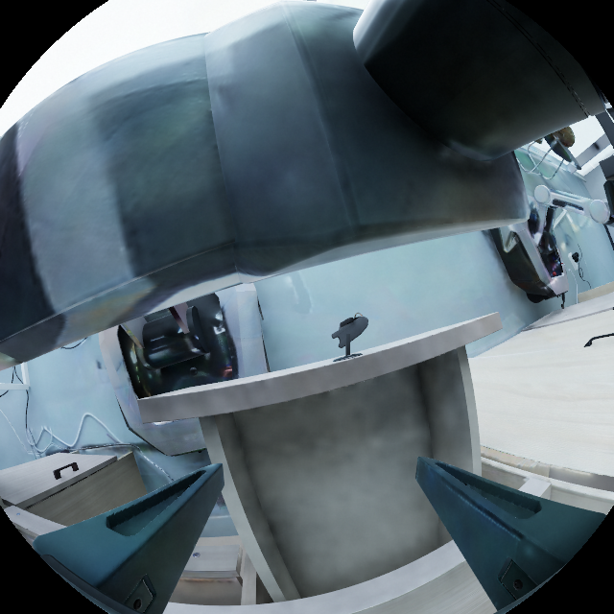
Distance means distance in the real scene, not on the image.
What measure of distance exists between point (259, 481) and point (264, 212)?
253 mm

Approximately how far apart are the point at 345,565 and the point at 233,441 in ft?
0.77

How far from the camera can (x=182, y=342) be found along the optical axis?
0.56 metres

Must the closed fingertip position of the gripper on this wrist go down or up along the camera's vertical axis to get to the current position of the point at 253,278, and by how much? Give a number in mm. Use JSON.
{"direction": "up", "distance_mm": 75}

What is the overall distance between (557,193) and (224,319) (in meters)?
1.51

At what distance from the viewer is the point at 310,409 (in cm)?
23.9

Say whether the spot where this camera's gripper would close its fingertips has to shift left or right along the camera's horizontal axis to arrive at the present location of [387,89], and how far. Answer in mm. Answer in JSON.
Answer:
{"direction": "right", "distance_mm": 19}

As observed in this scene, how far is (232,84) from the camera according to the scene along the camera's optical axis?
6.5cm

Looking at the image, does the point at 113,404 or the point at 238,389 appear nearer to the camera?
the point at 238,389

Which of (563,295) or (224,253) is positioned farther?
(563,295)

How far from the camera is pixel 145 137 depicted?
2.69 inches

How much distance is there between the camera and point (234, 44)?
0.189 feet

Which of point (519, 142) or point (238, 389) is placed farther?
point (238, 389)

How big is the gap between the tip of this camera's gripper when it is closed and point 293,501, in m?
0.20

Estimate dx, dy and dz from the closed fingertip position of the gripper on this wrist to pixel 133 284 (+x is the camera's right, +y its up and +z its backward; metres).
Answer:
(-0.073, 0.072, -0.007)

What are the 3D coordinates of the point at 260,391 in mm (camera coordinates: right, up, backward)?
(-28, -51, -145)

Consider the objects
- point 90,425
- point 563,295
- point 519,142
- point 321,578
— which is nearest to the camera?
point 519,142

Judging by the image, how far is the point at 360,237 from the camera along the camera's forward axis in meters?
0.06

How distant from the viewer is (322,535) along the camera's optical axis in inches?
7.99

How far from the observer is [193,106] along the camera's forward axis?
0.232ft

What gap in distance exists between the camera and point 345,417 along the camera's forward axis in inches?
9.49

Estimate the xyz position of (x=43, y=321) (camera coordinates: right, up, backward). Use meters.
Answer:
(-0.122, -0.007, -0.071)

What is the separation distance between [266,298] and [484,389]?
0.73 meters

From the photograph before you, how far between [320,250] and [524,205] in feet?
0.31

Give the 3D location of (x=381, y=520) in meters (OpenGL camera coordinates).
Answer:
(0.089, -0.254, -0.215)

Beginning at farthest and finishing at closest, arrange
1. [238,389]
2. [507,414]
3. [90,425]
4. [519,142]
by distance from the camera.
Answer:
[90,425]
[507,414]
[238,389]
[519,142]

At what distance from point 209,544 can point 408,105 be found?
3.759ft
